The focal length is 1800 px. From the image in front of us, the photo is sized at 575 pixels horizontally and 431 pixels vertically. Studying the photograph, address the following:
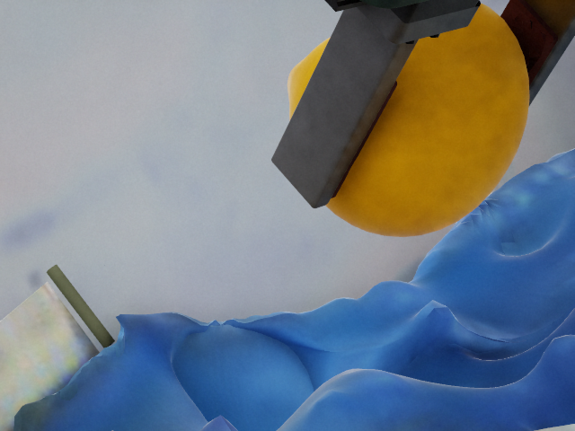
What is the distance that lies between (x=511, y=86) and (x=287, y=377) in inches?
11.58

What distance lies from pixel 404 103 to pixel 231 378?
28.8 centimetres

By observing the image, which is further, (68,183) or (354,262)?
(354,262)

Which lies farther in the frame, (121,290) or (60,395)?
(121,290)

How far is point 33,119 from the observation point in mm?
677

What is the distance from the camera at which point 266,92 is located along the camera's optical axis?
77.2 cm

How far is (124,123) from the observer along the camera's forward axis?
0.710 metres

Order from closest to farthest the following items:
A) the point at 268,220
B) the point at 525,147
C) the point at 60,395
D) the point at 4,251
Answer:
1. the point at 60,395
2. the point at 4,251
3. the point at 268,220
4. the point at 525,147

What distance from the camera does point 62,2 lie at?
69.6cm

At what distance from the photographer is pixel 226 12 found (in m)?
0.761

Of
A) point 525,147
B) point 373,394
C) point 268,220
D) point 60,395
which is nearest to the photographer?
point 373,394

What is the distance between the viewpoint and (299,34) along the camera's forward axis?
79.3cm

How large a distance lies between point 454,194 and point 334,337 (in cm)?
28.1

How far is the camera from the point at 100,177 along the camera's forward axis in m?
0.697

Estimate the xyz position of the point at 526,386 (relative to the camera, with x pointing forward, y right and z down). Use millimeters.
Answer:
(588, 78, 56)

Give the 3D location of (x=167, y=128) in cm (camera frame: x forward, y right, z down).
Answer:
(72.7, -4.8, -3.5)

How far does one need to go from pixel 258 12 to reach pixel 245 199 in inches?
3.32

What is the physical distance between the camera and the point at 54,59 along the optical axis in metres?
0.689

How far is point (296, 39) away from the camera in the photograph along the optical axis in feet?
2.594

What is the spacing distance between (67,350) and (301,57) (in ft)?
0.662

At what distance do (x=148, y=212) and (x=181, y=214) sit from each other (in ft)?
0.057

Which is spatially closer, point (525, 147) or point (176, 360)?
point (176, 360)

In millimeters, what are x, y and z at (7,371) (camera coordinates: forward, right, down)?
(638, -99, 55)
